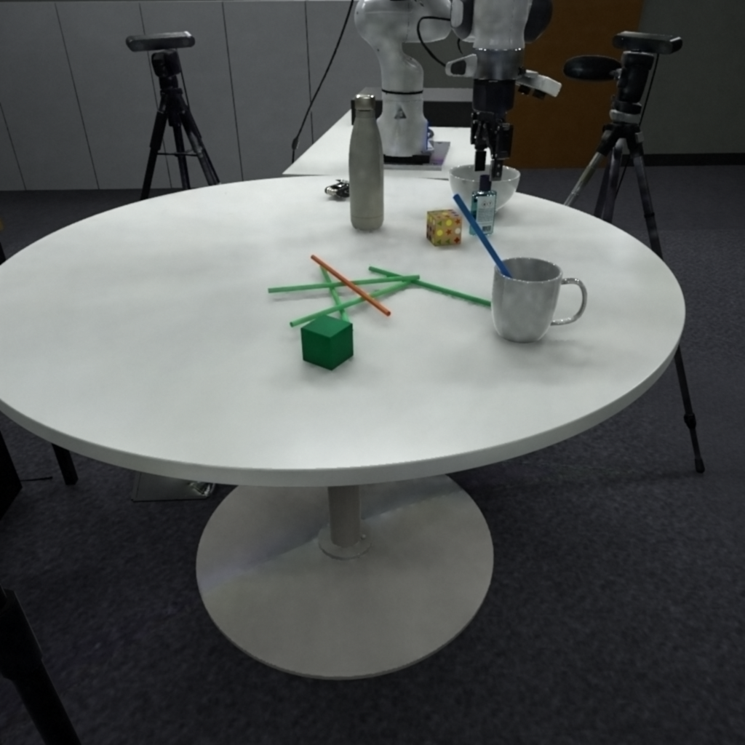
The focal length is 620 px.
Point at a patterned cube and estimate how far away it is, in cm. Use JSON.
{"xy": [441, 231], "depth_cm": 116.6}
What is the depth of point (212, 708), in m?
1.163
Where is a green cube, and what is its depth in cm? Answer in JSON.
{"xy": [325, 348], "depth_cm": 77.8}
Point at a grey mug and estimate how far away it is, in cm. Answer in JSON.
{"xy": [523, 318], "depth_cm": 81.7}
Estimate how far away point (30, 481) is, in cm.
171.0
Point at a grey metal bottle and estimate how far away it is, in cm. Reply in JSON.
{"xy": [365, 136], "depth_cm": 116.0}
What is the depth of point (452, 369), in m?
0.793
